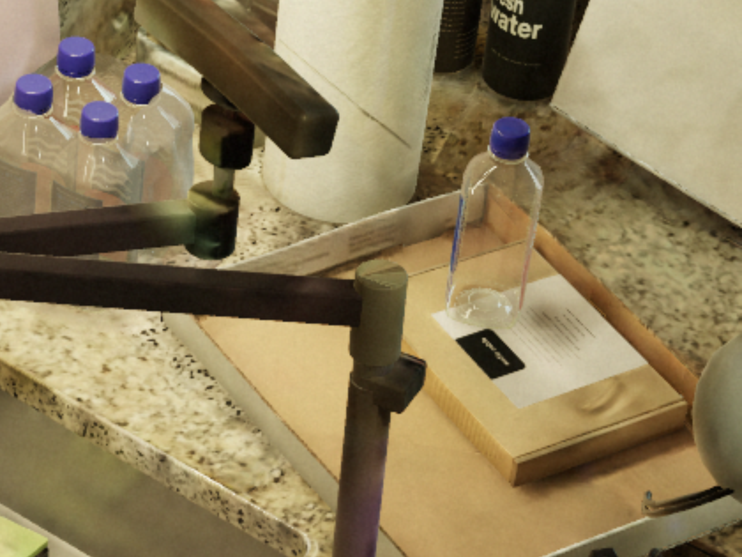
the clear blue capped bottle located at (516, 191) real width ... 0.06 metres
est. distance the clear blue capped bottle located at (516, 191) to the bottle located at (36, 85) ... 0.39 metres
the clear blue capped bottle located at (516, 191) camera depth ... 2.55 metres
